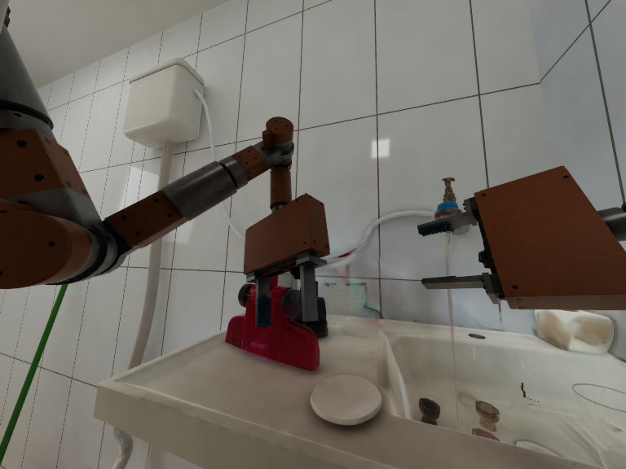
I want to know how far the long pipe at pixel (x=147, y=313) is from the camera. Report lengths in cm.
The depth is 86.0 centimetres.
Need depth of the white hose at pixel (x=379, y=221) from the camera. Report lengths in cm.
Looks like 63.3 centimetres.
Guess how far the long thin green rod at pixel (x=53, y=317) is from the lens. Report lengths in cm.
The camera is 101.9 centimetres from the long thin green rod at pixel (x=53, y=317).
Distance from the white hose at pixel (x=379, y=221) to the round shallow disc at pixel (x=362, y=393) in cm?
They're about 46.9 centimetres apart.
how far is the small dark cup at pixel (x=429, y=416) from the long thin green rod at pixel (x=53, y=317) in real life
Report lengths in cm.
168.6 centimetres
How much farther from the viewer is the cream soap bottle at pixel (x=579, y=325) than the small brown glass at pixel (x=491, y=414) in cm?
It's 6.4 centimetres deeper.
